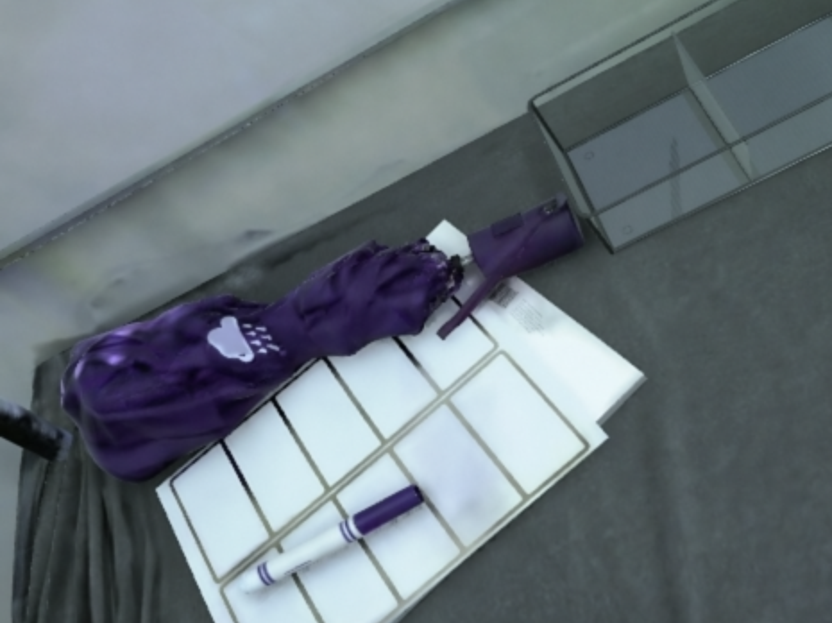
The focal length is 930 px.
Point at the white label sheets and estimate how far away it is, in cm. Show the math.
Location: (403, 407)
Edge pixels: (209, 609), (525, 343)
Size in the image = √((525 − 209)² + (609 − 343)²) = 413 px
Physical size ≈ 28.0 cm
Depth = focal length × physical size / size in the image = 930 × 28.0 / 413 = 63.1 cm
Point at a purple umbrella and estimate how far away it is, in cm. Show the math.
Location: (373, 294)
Edge pixels: (77, 424), (584, 242)
Size in the image = √((584 − 77)² + (424 − 242)²) = 539 px
Physical size ≈ 38.0 cm
Depth = focal length × physical size / size in the image = 930 × 38.0 / 539 = 65.6 cm
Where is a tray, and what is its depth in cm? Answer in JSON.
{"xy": [661, 147], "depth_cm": 66.4}
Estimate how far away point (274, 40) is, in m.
0.64
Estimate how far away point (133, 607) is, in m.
0.66
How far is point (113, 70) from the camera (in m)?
0.63
